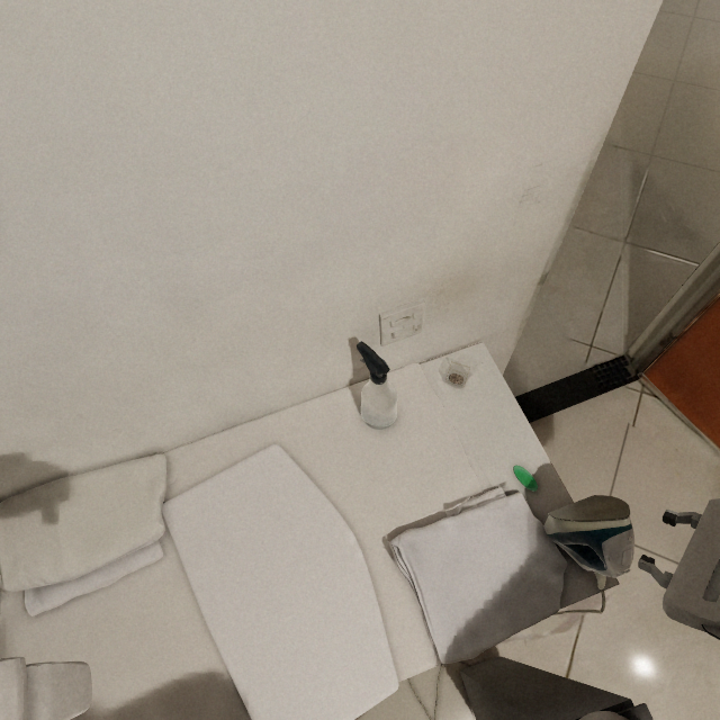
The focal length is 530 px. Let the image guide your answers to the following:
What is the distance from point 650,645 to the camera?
1706 millimetres

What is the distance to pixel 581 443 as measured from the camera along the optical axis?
2.009 m

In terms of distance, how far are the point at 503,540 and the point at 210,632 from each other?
1.827 ft

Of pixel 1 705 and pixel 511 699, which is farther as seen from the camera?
pixel 511 699

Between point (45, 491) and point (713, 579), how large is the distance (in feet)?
3.668

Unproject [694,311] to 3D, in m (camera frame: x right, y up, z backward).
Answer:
(1.070, 0.156, -1.699)

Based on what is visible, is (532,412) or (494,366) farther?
(532,412)

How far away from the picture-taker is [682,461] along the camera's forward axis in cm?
195.4

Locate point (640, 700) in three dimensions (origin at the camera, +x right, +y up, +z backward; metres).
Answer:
(0.867, -1.052, -1.642)

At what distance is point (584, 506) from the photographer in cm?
92.8

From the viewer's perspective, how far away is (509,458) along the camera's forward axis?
1.085 meters

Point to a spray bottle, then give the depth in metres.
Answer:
(380, 399), 1.021 metres

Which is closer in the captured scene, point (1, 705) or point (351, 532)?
point (1, 705)

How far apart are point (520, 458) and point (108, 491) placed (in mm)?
820

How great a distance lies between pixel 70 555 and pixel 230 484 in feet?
1.012

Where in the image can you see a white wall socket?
(407, 323)

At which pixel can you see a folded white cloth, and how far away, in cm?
(514,577), 95.6 cm

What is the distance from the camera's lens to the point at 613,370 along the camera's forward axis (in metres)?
2.114

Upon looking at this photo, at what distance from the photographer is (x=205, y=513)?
1.049m

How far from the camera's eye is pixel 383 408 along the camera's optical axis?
40.79 inches
